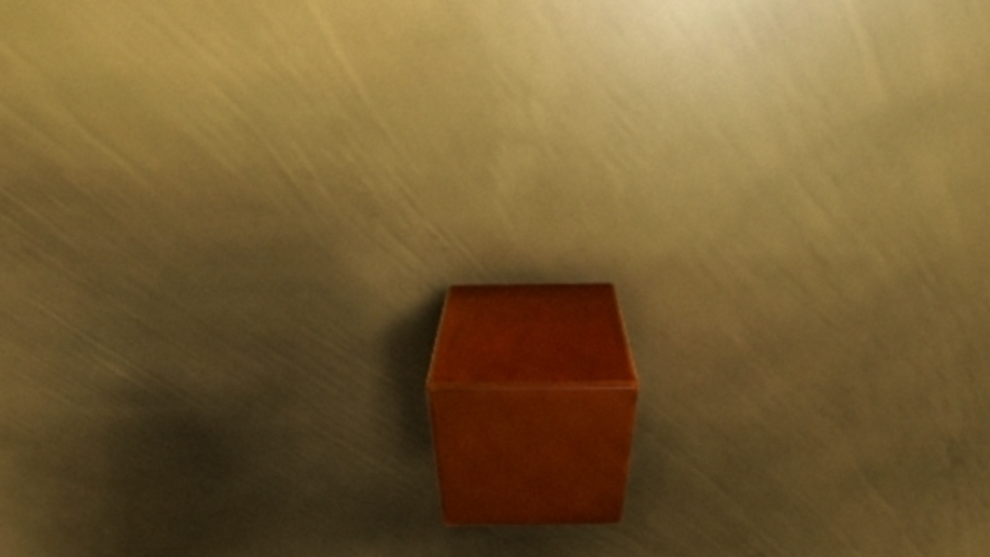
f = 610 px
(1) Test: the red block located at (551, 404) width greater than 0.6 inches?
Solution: Yes
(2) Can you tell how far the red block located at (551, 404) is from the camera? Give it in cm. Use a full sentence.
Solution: From where the picture was taken, the red block located at (551, 404) is about 11.3 centimeters away.
